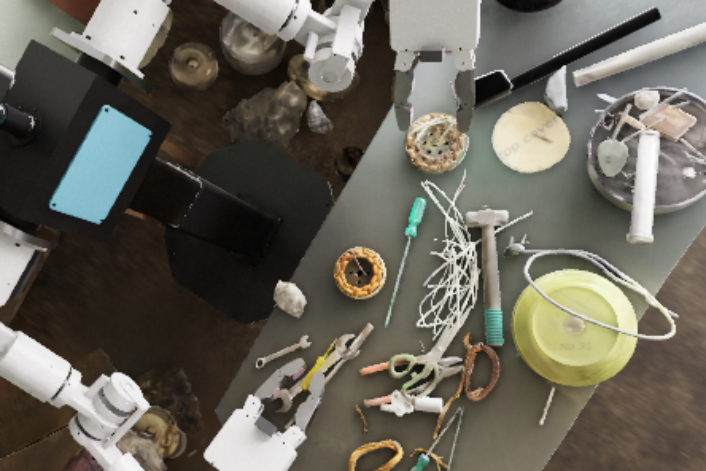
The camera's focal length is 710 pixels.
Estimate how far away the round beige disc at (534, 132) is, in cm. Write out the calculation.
Real size ≈ 14.0 cm
Endpoints: (504, 163), (554, 113)
Apparent size = sqrt((554 - 504)^2 + (163 - 113)^2) = 71 px
Distance = focal length * real size / apparent size = 710 * 14.0 / 71 = 140.0 cm
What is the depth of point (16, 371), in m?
1.42
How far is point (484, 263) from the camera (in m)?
1.45
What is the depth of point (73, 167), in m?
1.27
